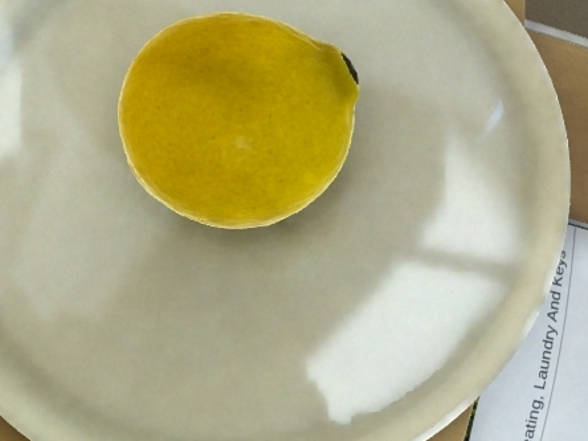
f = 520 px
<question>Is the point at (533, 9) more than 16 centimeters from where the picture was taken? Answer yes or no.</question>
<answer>Yes</answer>
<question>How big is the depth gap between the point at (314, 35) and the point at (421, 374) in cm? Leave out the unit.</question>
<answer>4.3</answer>
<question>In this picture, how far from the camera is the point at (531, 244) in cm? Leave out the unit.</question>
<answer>17.4</answer>
